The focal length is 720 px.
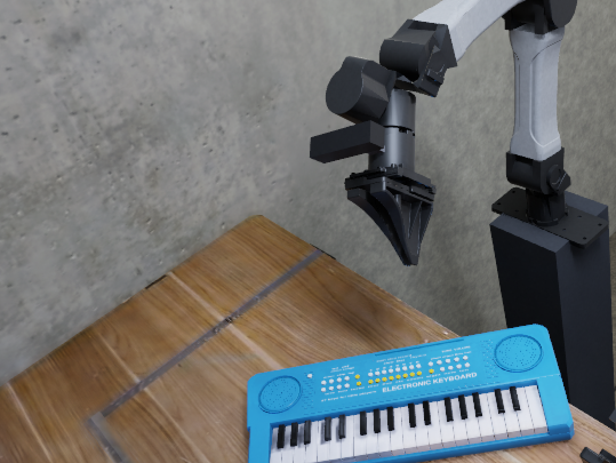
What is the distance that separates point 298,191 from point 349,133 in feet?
2.384

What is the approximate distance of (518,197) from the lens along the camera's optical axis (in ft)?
4.171

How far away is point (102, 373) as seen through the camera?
1.234m

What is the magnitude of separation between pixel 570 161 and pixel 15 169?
4.995 feet

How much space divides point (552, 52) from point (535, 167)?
0.173 metres

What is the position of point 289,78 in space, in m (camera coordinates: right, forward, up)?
(-0.034, 1.427, 0.297)

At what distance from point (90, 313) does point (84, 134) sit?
0.333m

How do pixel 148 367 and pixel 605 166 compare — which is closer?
pixel 148 367

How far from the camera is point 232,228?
4.798 feet

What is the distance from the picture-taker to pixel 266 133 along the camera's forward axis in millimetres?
1438

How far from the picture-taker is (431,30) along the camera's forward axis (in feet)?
2.928

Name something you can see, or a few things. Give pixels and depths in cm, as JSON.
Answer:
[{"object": "blue keyboard", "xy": [472, 373], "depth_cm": 94.1}]

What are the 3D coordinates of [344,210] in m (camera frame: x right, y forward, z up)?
(0.083, 1.624, 0.045)

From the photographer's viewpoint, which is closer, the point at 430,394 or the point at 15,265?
the point at 430,394

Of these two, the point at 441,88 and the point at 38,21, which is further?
the point at 441,88

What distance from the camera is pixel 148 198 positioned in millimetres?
1336

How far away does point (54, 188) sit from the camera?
1.232 metres

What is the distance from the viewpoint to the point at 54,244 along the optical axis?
126.2 cm
